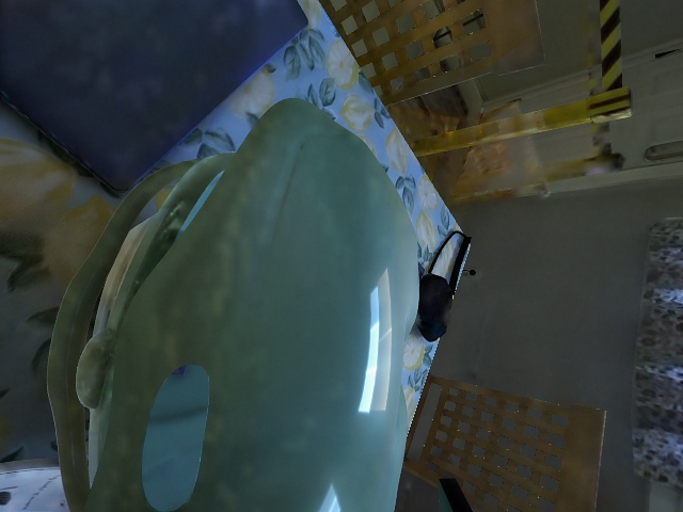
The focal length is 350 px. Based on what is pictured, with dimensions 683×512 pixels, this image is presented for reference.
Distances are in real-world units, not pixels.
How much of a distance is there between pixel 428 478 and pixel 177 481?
1.06 m

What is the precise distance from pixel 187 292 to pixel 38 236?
0.28 metres

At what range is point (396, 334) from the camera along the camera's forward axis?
0.624 ft

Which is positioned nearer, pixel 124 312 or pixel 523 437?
pixel 124 312

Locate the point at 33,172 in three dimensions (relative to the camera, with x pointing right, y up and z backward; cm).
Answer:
(-26.9, 7.3, -30.3)

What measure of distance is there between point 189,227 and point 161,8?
0.36 metres

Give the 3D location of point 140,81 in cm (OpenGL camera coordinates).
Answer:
(-20.0, 17.4, -34.5)

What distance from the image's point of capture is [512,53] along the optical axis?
0.70 m

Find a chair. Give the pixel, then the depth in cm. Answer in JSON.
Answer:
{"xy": [584, 429], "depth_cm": 101.3}

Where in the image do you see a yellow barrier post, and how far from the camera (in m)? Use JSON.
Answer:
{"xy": [534, 123], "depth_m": 1.191}

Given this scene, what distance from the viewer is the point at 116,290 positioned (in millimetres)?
267

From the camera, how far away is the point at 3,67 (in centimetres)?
27.8

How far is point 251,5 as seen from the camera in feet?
1.41

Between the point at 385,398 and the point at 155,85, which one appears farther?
the point at 155,85

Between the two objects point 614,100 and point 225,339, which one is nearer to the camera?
point 225,339

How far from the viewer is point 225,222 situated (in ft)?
0.42

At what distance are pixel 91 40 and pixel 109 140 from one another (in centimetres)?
9.0

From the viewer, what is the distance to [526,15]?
2.181ft

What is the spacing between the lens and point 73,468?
246 millimetres
